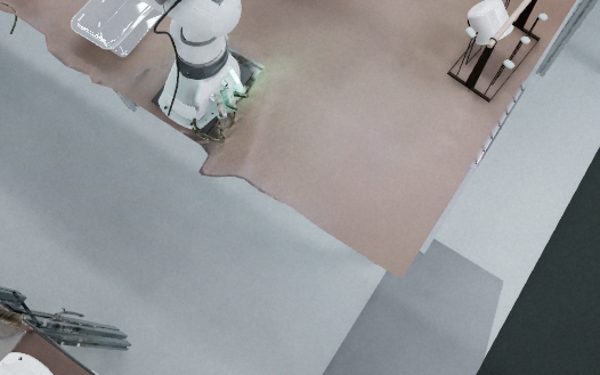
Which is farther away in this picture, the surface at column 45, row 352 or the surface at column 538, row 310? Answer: The surface at column 538, row 310
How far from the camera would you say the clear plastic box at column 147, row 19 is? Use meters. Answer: 1.47 meters
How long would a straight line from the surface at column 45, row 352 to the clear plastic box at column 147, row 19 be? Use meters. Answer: 0.83 meters
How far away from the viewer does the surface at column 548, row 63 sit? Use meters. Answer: 2.14 meters
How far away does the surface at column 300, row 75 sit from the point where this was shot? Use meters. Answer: 1.45 meters
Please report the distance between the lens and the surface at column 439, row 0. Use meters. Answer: 1.49 meters
